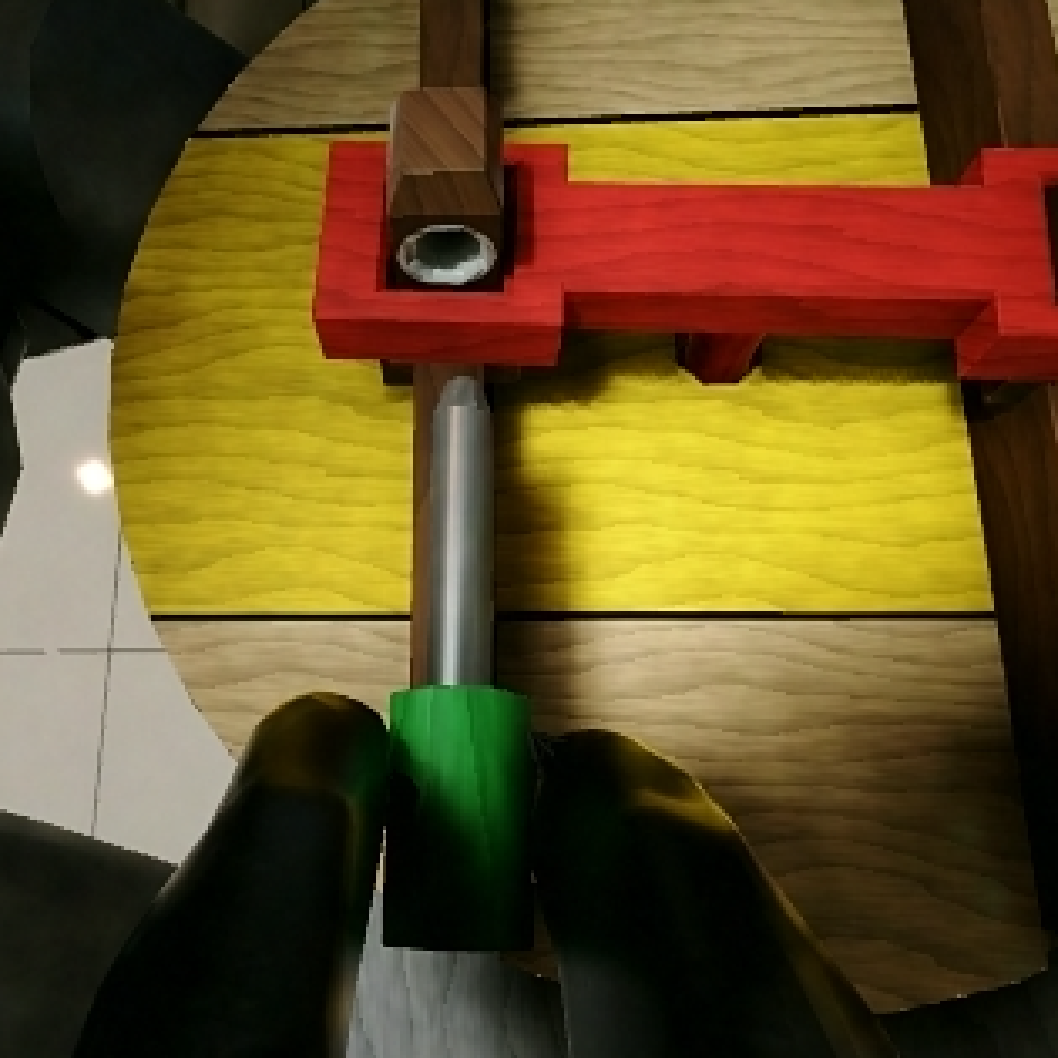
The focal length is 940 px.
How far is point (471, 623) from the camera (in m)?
0.102
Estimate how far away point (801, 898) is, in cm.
12.9
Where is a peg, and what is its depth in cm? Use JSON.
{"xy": [451, 844], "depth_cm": 9.1}
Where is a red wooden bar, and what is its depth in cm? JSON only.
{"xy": [717, 293], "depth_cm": 12.2}
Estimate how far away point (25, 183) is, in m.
0.240
